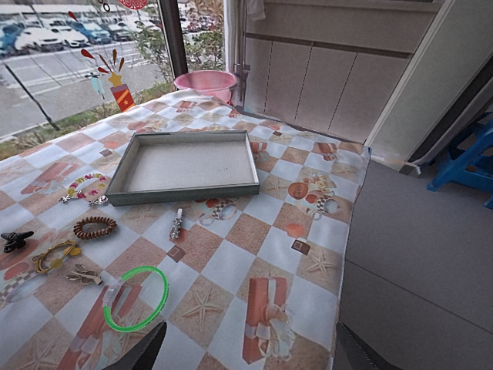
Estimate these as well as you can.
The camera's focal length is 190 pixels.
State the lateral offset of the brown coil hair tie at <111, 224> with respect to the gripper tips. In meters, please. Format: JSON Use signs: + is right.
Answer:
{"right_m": -0.240}
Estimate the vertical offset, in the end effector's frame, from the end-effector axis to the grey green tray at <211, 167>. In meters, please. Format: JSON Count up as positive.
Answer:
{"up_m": 0.096}
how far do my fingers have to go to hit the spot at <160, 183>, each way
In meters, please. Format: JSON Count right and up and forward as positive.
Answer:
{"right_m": -0.194, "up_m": 0.059, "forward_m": 0.307}
